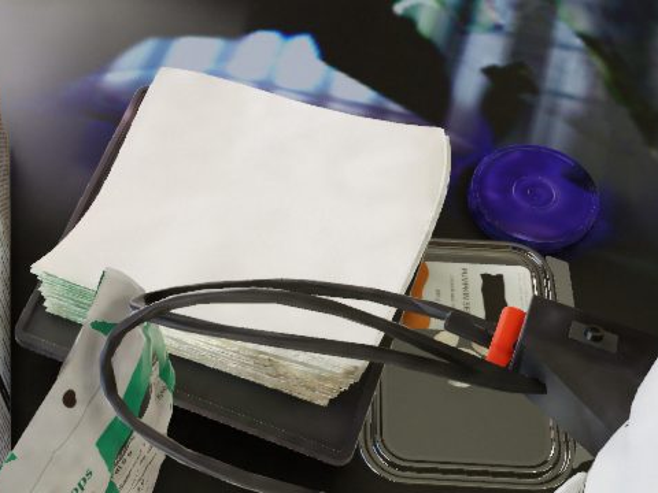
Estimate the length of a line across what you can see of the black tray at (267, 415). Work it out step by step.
Physical span ≈ 10.4 cm
Opposite edges: (178, 406), (367, 414)
Apparent span = √((367 - 178)² + (414 - 406)²) = 189 px
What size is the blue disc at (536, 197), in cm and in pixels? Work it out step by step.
Physical span ≈ 8.5 cm
Opposite edges: (471, 179), (596, 215)
Apparent span = √((596 - 471)² + (215 - 179)²) = 130 px
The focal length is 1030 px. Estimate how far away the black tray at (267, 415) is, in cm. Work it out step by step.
Depth = focal length · physical span / apparent span = 1030 · 10.4 / 189 = 56.7 cm
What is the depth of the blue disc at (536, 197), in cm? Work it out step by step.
Depth = focal length · physical span / apparent span = 1030 · 8.5 / 130 = 67.3 cm
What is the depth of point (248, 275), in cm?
55.8
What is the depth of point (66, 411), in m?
0.394
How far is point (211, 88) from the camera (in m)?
0.642
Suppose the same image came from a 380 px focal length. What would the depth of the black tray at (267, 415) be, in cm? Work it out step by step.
Depth = focal length · physical span / apparent span = 380 · 10.4 / 189 = 20.9 cm
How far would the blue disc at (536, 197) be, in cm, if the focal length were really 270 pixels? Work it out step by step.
Depth = focal length · physical span / apparent span = 270 · 8.5 / 130 = 17.7 cm
